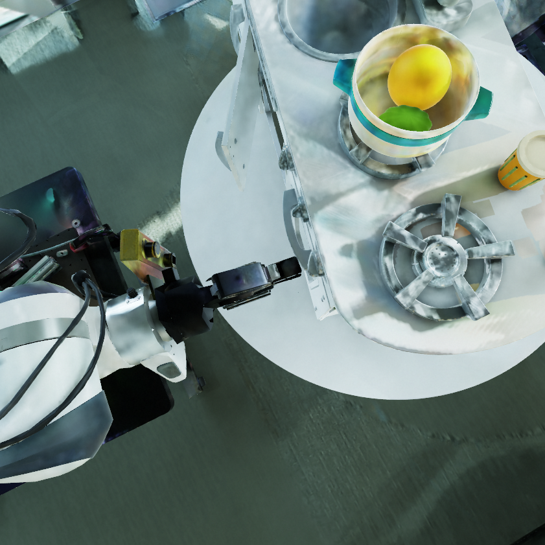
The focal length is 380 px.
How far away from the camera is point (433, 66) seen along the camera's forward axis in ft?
1.182

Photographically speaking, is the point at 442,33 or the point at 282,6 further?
the point at 282,6

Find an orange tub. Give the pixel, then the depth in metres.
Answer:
[516, 174], 0.395 metres

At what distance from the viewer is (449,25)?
45.5 cm

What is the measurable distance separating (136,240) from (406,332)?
0.317m

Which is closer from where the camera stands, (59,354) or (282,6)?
(59,354)

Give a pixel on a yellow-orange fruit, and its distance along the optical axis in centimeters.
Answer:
(423, 63), 36.1 centimeters

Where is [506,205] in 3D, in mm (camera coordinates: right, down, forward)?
(267, -76, 422)

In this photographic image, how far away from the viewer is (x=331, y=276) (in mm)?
421

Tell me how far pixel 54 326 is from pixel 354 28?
0.551m

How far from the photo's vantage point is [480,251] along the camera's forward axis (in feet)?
1.280

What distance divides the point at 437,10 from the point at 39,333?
0.569 meters

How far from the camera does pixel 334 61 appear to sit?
465 millimetres

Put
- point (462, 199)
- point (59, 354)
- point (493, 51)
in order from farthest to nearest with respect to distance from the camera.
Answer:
point (493, 51) → point (462, 199) → point (59, 354)

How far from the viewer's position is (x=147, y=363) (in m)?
0.455

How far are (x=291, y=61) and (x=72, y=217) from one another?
2.060ft

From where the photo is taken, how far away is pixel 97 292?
1.340 ft

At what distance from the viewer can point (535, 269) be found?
1.339ft

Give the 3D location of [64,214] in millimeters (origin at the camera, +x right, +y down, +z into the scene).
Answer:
(-471, -133, 858)

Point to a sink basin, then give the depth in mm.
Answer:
[319,19], 541 mm
